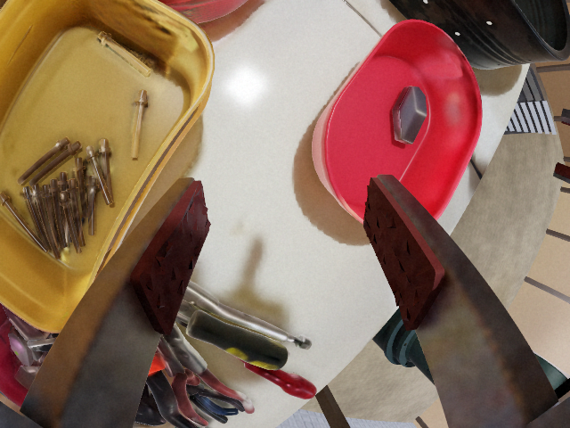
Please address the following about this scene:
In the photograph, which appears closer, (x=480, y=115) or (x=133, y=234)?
(x=133, y=234)

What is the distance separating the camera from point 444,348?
3.3cm

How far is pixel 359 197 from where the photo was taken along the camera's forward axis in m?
0.24

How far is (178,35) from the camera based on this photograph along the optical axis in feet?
0.37

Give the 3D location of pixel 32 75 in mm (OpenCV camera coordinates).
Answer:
(-198, -108, 112)

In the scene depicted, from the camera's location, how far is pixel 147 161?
0.543 ft

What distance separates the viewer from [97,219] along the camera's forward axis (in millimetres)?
159

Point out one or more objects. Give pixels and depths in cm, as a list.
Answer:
- long bolt (65,155): 13.5 cm

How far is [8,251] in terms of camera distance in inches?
4.37

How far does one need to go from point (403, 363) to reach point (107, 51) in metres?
0.58

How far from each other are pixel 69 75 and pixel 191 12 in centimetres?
10.5

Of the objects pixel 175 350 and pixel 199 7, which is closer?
pixel 199 7

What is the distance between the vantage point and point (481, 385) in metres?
0.02

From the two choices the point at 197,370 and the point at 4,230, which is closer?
the point at 4,230

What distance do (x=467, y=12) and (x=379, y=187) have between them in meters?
0.25

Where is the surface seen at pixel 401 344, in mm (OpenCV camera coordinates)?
(196, 220, 369)

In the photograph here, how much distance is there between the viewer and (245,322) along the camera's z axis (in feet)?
0.76

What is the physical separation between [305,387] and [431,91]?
36.8cm
